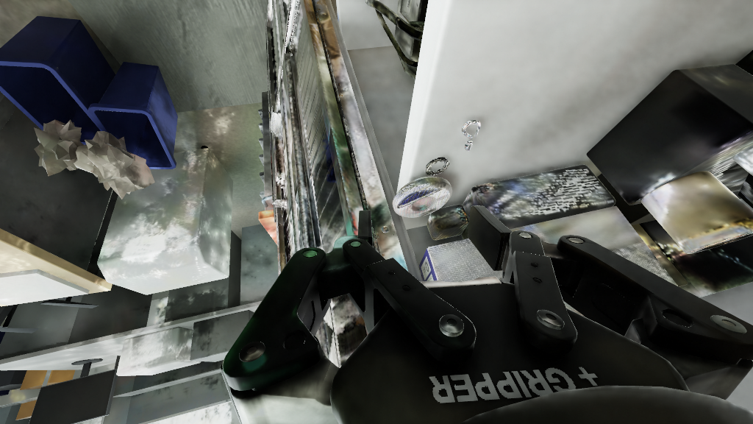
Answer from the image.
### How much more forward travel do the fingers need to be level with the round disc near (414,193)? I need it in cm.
about 1.6cm

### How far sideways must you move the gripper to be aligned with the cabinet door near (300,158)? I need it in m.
0.140m left

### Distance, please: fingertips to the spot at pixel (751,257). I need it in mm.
about 308mm

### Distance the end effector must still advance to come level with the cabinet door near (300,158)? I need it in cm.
about 29.4cm

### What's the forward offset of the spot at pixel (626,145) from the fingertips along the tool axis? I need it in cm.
about 2.3cm

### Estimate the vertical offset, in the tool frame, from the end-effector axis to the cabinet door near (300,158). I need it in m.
0.023m down

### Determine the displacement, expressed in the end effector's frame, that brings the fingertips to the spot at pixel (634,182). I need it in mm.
148mm right / 19mm up / 12mm forward

